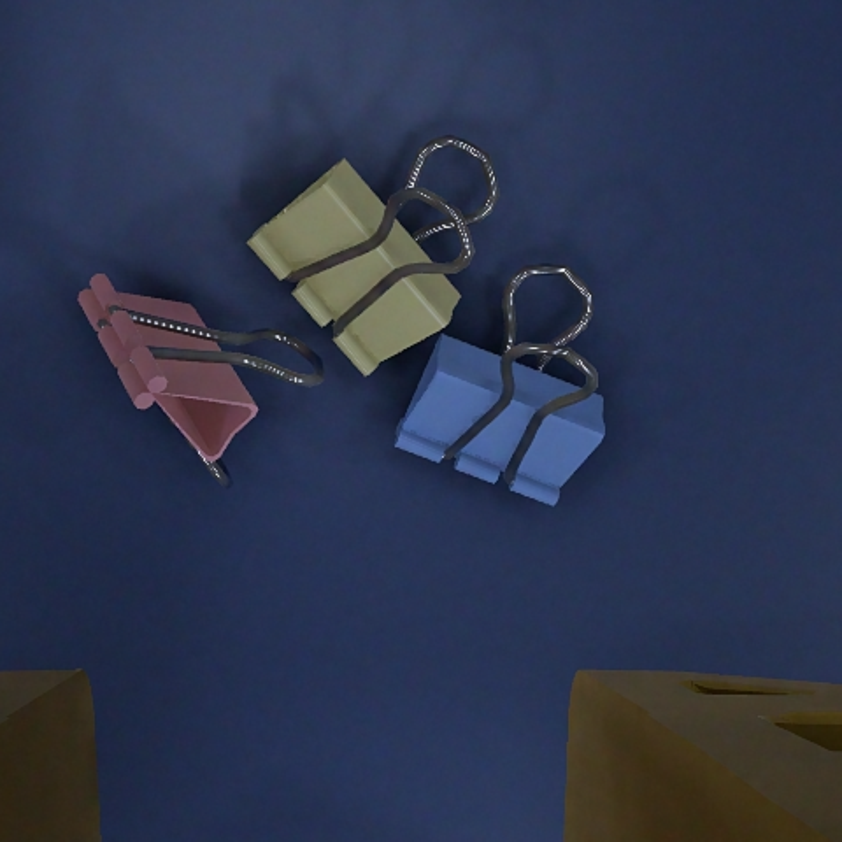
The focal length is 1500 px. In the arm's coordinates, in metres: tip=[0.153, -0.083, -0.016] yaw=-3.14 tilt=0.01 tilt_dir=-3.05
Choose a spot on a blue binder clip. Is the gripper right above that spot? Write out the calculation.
Blue binder clip: pixel (495, 427)
Going straight down, the gripper lands at: (327, 443)
Error right in the image ~ 0.013 m
Error up in the image ~ 0.003 m
Image right, in the arm's axes = (cos(yaw), sin(yaw)) = (cos(-3.14), sin(-3.14)) = (-1.000, -0.002)
Image up, in the arm's axes = (-sin(yaw), cos(yaw)) = (0.002, -1.000)
Move = error right * image right + error up * image up = 0.013 * (-1.000, -0.002) + 0.003 * (0.002, -1.000) = (-0.013, -0.003) m
Target = tip + move = (0.153, -0.083) + (-0.013, -0.003) = (0.140, -0.086) m
Distance to move = sqrt((-0.013)**2 + (-0.003)**2) = 0.013 m
Lined up (within 0.02 m)? 0.013 < 0.02, so yes
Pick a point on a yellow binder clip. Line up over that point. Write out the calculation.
Yellow binder clip: pixel (379, 286)
Going straight down, the gripper lands at: (327, 443)
Error right in the image ~ 0.004 m
Error up in the image ~ 0.015 m
Image right, in the arm's axes = (cos(yaw), sin(yaw)) = (cos(-3.14), sin(-3.14)) = (-1.000, -0.002)
Image up, in the arm's axes = (-sin(yaw), cos(yaw)) = (0.002, -1.000)
Move = error right * image right + error up * image up = 0.004 * (-1.000, -0.002) + 0.015 * (0.002, -1.000) = (-0.004, -0.015) m
Target = tip + move = (0.153, -0.083) + (-0.004, -0.015) = (0.149, -0.098) m
Distance to move = sqrt((-0.004)**2 + (-0.015)**2) = 0.016 m
Lined up already (within 0.02 m)? 0.016 < 0.02, so yes
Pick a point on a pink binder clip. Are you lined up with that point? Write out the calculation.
Pink binder clip: pixel (185, 376)
Going straight down, the gripper lands at: (327, 443)
Error right in the image ~ -0.011 m
Error up in the image ~ 0.010 m
Image right, in the arm's axes = (cos(yaw), sin(yaw)) = (cos(-3.14), sin(-3.14)) = (-1.000, -0.002)
Image up, in the arm's axes = (-sin(yaw), cos(yaw)) = (0.002, -1.000)
Move = error right * image right + error up * image up = -0.011 * (-1.000, -0.002) + 0.010 * (0.002, -1.000) = (0.011, -0.010) m
Target = tip + move = (0.153, -0.083) + (0.011, -0.010) = (0.164, -0.093) m
Distance to move = sqrt(0.011**2 + (-0.010)**2) = 0.015 m
Lined up (within 0.02 m)? 0.015 < 0.02, so yes
